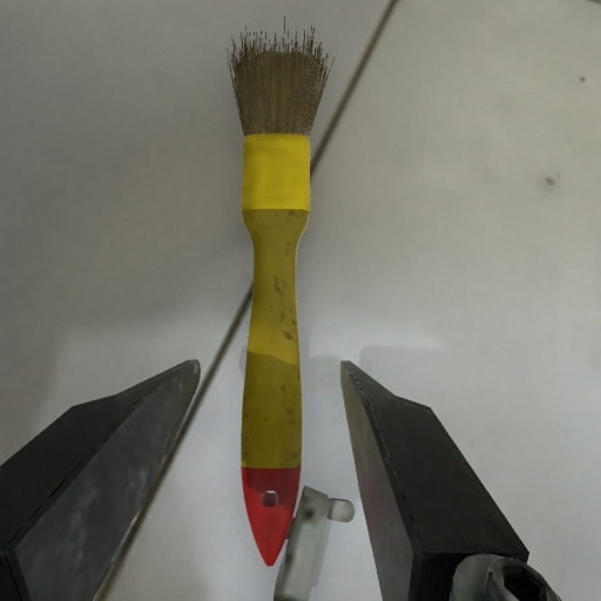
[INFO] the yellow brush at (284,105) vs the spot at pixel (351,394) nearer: spot at pixel (351,394)
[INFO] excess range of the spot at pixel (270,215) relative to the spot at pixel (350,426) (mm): 40
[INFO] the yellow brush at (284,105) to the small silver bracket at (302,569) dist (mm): 164
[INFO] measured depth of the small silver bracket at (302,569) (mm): 94
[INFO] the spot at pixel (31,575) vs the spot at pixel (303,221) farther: spot at pixel (303,221)
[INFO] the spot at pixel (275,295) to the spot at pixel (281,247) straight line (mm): 18
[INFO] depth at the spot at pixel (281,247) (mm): 112
